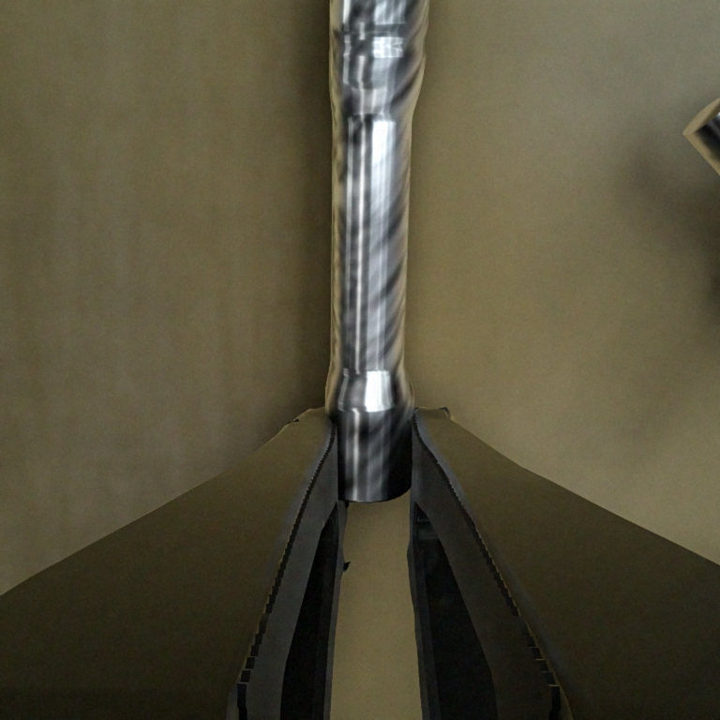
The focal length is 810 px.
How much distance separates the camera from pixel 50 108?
0.348 feet

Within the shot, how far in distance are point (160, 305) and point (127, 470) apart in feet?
0.087

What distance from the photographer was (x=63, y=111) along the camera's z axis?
10.6 centimetres

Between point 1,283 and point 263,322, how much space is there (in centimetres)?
3.7

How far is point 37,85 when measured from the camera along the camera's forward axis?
105mm

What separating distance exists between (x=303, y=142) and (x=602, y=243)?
4.2cm

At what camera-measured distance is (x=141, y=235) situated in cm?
11.1

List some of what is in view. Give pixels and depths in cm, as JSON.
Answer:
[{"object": "silver extension bar", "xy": [382, 404], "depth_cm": 10.0}]

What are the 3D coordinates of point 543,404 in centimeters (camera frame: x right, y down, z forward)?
(2.7, 0.6, 11.8)

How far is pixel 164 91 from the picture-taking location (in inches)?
4.14

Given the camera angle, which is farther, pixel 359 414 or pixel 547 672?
pixel 359 414

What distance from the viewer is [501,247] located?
111mm

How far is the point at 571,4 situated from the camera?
0.101 meters

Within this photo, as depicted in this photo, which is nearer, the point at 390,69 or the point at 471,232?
the point at 390,69

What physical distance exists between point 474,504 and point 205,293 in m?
0.061

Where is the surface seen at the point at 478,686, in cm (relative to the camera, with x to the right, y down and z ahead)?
(1.3, 3.5, 8.8)

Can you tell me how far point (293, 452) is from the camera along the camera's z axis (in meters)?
0.083

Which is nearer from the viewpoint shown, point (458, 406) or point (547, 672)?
point (547, 672)
